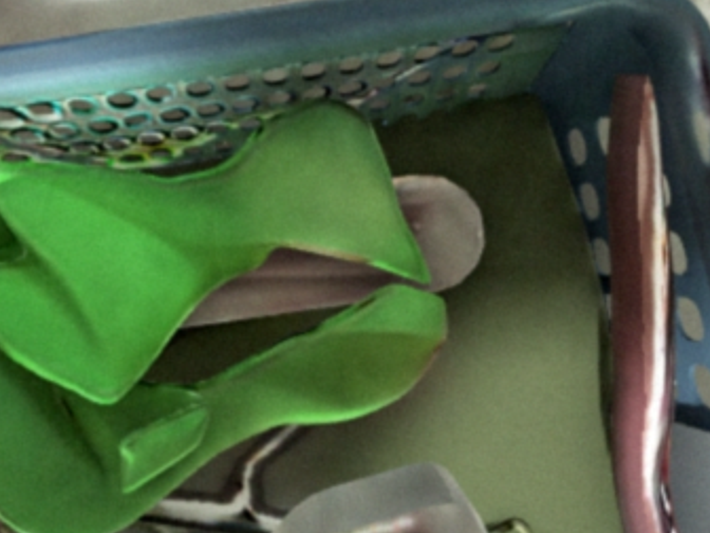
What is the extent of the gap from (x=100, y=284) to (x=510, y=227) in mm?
119

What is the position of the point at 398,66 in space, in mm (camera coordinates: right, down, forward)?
(12, -57, 146)

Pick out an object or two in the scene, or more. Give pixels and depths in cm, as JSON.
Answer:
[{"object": "bright green cloth", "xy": [64, 464], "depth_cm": 13.0}]

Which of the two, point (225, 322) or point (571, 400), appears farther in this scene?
point (571, 400)

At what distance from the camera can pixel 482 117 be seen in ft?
0.589

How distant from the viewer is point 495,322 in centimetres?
17.5

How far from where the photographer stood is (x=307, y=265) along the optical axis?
153 millimetres

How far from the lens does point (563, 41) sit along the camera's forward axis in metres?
0.149

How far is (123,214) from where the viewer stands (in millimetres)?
131

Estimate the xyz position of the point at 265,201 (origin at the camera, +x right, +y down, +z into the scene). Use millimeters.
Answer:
(-24, -19, 144)

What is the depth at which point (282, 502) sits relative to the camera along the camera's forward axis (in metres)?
0.187

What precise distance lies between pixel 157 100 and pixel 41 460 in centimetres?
9.2

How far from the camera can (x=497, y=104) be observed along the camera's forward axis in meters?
0.179

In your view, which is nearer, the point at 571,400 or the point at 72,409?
the point at 72,409

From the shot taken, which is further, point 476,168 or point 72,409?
point 476,168

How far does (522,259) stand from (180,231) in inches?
4.04

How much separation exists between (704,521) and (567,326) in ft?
0.181

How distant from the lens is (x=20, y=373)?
136 millimetres
